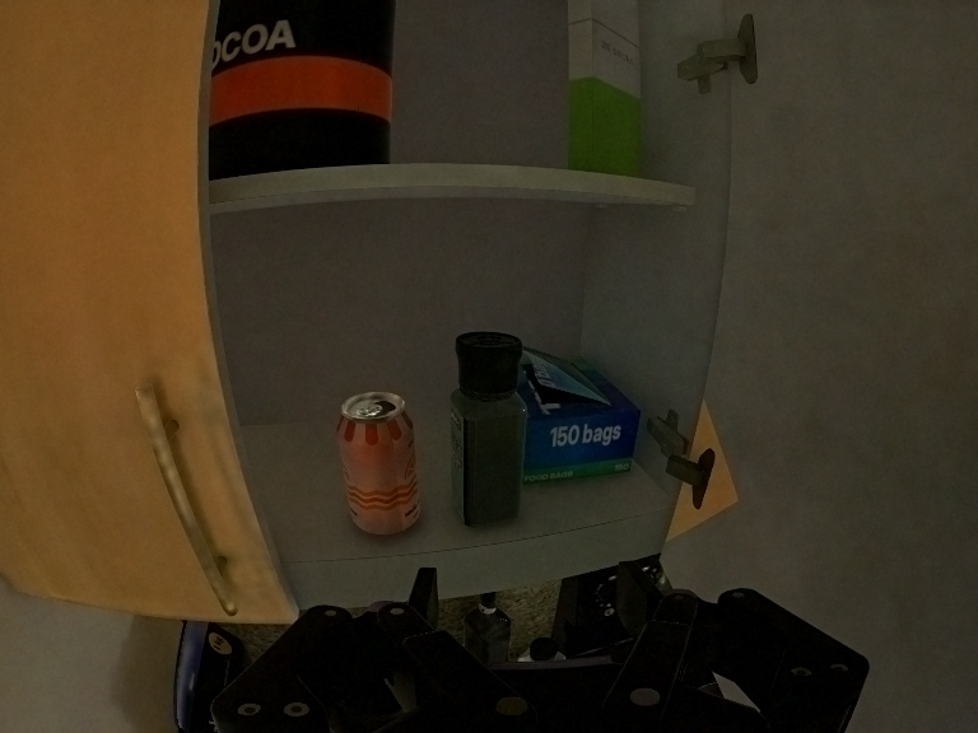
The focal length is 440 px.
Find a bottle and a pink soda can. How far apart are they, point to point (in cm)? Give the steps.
Bottle: pixel (485, 442), depth ~ 35.7 cm
Pink soda can: pixel (363, 444), depth ~ 32.8 cm
Gap in the image plane ~ 9.5 cm
Depth gap = 35.7 - 32.8 = 2.9 cm
Distance = sqrt(gap in the image plane**2 + depth gap**2) = sqrt(9.5**2 + 2.9**2) = 9.9 cm
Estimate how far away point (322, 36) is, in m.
0.264
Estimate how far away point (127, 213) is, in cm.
19.5
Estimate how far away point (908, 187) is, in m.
0.128
